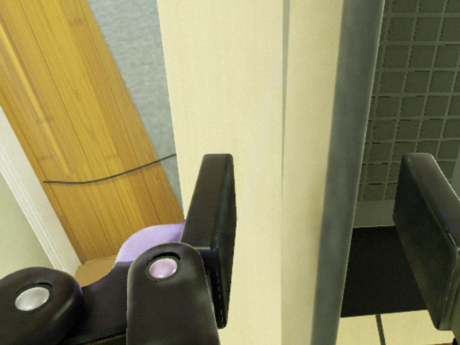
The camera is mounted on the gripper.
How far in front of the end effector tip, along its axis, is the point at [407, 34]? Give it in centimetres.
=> 19.8 cm
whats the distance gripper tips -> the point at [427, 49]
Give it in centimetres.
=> 22.2 cm
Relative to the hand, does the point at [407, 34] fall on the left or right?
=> Right
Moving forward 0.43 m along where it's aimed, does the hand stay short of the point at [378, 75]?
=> Nope
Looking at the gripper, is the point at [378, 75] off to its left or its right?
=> Right
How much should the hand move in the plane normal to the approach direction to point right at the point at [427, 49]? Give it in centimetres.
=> 9.6 cm right, 1.6 cm down
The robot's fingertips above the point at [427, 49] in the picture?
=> Nope
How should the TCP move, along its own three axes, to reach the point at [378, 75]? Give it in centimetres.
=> 6.3 cm right, 3.4 cm down, 19.7 cm forward
